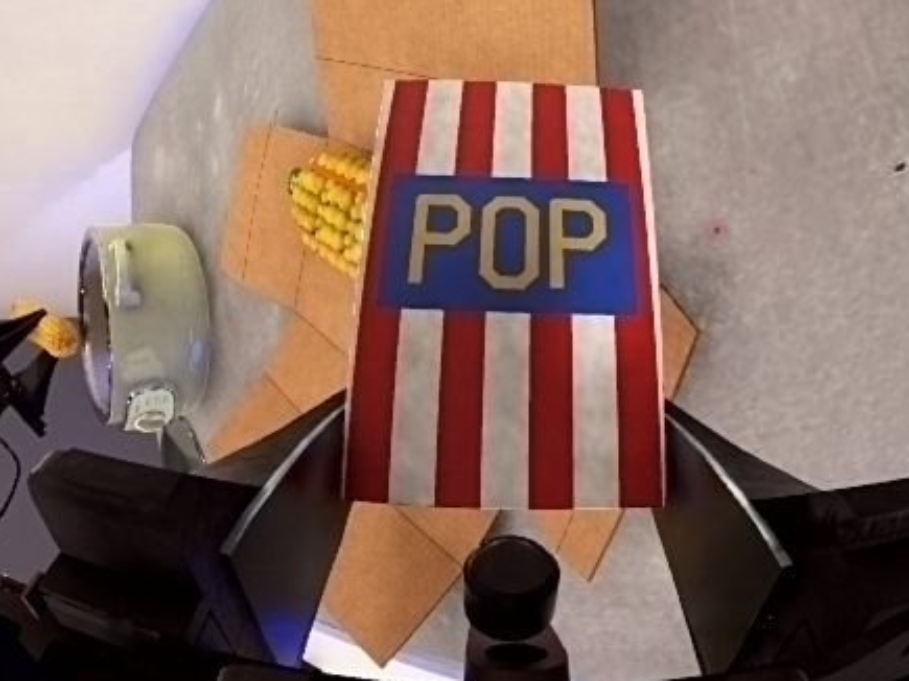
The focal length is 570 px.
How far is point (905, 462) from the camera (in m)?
0.197
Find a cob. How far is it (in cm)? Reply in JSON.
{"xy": [339, 170], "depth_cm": 34.9}
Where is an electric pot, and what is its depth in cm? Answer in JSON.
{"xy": [151, 341], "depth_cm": 52.3}
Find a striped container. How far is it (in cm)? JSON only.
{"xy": [467, 404], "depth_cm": 10.6}
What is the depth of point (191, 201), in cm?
65.1
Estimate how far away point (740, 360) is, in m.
0.246
